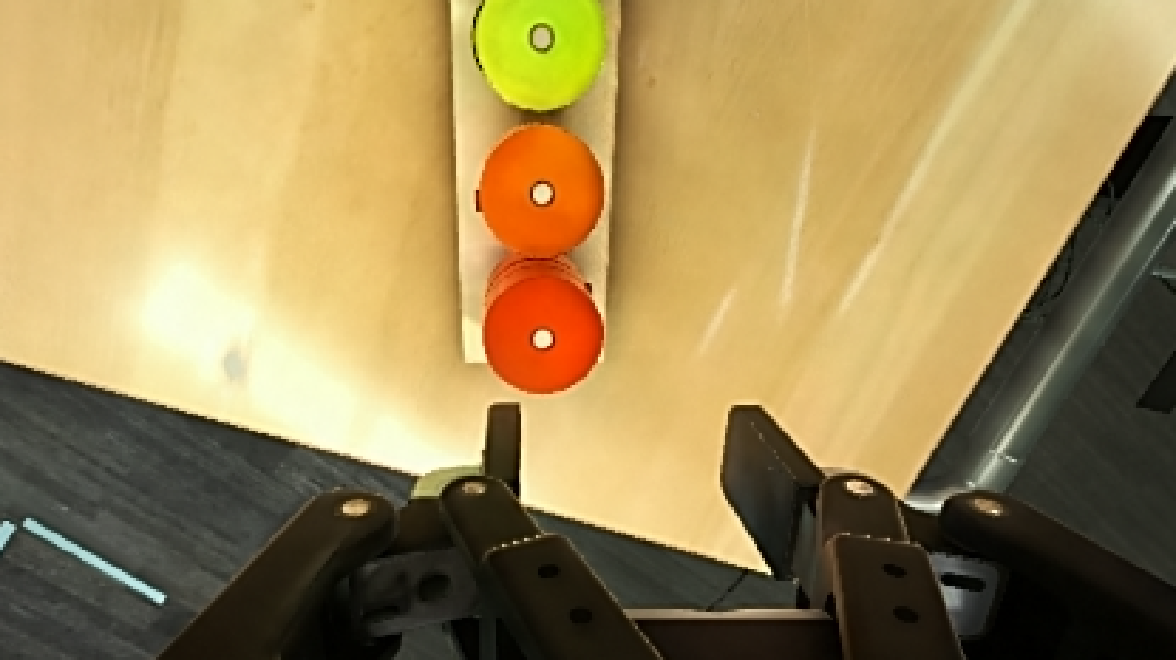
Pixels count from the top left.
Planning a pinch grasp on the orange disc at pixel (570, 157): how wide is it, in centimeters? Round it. 4 centimeters
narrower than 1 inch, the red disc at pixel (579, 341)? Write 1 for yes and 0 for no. 0
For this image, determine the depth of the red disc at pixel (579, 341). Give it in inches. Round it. 8 inches
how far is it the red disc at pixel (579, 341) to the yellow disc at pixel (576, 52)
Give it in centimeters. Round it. 8 centimeters
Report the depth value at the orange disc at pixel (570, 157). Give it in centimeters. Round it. 20 centimeters
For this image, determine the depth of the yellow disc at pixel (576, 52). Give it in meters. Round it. 0.20 meters
